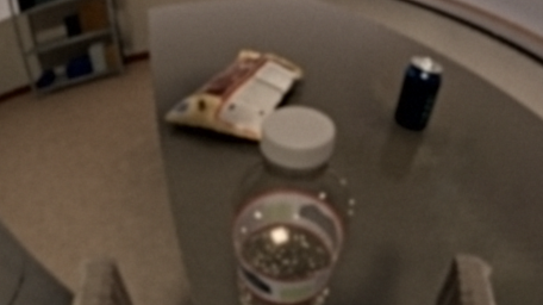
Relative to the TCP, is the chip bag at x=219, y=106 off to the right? no
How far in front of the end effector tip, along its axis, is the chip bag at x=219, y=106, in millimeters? 345 mm
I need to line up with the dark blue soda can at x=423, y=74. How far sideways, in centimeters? right: 22.5 cm
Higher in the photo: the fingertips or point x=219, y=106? point x=219, y=106
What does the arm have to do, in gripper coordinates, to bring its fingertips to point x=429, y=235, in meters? right: 0.178 m, down: 0.117 m, forward: 0.167 m
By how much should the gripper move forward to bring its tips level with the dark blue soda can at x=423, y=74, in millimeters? 342 mm
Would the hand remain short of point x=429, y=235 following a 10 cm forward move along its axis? yes
